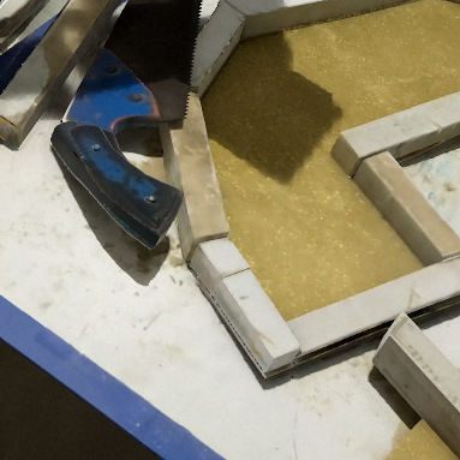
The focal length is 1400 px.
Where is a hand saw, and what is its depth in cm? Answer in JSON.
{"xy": [139, 57], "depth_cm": 107.8}
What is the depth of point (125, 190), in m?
0.959
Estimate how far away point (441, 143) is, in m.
1.161
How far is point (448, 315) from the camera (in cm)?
104.8
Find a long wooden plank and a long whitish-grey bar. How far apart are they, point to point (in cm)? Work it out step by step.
Long wooden plank: pixel (42, 65), depth ≈ 103.4 cm
Long whitish-grey bar: pixel (446, 410), depth ≈ 93.9 cm
Gap across the image ≈ 37.6 cm
Depth gap = 103.4 − 93.9 = 9.5 cm
Straight-line distance = √(gap across the image² + depth gap²) = √(37.6² + 9.5²) = 38.8 cm
